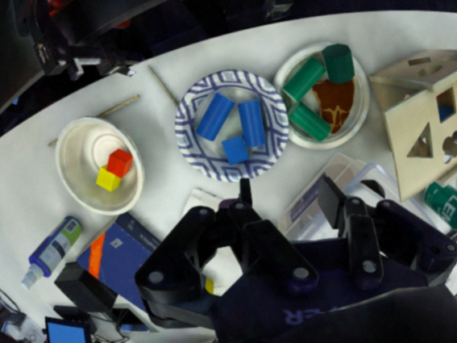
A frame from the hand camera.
Distance from the claw tips to the wooden shape sorter box at (434, 75) is estimated at 22.4 cm.
Looking down the gripper's axis, the fingertips are behind the white bowl at (88, 146) by 17.1 cm.
In the photo, the yellow cube at (108, 177) is found to the left of the gripper.
Of the green cylinder at (313, 71) and the spot at (214, 292), the one the claw is nearest to is the green cylinder at (313, 71).
Distance from the fingertips to the spot at (101, 170): 28.9 cm.
